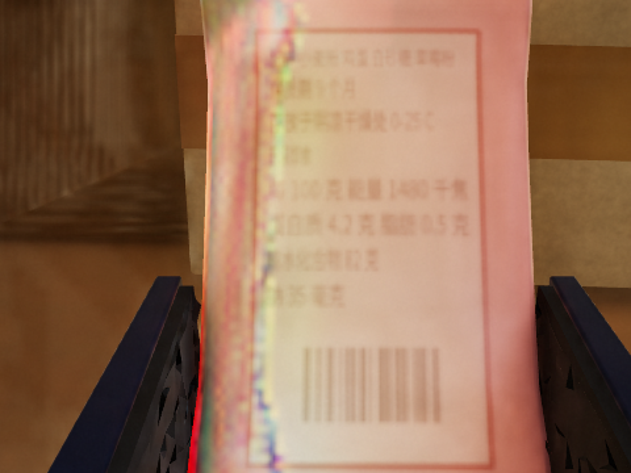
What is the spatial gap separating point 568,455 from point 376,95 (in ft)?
0.182

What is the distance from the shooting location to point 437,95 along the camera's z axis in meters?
0.112

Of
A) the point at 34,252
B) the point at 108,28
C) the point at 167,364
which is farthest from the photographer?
the point at 34,252

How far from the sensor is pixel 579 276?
280 millimetres

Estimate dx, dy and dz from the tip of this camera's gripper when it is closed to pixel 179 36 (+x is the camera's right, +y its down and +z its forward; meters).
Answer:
(-0.051, -0.083, 0.132)

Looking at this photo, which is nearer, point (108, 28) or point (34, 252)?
point (108, 28)

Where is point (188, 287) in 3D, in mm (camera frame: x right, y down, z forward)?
(-19, 7, 115)

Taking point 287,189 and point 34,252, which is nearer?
point 287,189

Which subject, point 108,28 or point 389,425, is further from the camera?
point 108,28

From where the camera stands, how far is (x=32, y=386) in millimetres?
241

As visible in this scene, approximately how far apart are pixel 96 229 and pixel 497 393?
0.260m

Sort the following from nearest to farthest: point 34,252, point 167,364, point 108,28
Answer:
1. point 167,364
2. point 108,28
3. point 34,252

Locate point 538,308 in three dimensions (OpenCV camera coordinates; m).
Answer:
(0.032, 0.010, 0.112)

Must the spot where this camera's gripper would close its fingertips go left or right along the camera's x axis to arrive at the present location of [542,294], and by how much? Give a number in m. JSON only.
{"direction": "right", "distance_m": 0.025}

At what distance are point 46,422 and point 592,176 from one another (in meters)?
0.191

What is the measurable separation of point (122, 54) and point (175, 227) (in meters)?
0.075

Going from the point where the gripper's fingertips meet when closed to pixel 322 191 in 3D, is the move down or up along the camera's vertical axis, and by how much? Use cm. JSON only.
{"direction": "up", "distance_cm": 2.5}

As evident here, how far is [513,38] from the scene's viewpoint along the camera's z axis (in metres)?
0.117

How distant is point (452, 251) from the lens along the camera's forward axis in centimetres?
10.9

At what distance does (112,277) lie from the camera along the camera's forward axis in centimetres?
30.6

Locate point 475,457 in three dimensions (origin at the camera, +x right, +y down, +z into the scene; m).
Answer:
(0.022, 0.030, 0.107)

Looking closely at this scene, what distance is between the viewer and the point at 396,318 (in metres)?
0.107

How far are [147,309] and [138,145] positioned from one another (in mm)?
223

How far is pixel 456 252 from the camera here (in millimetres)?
109

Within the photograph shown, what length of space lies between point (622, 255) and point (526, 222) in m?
0.183

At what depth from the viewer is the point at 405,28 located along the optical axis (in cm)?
11.7

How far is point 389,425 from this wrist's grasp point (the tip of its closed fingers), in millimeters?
16
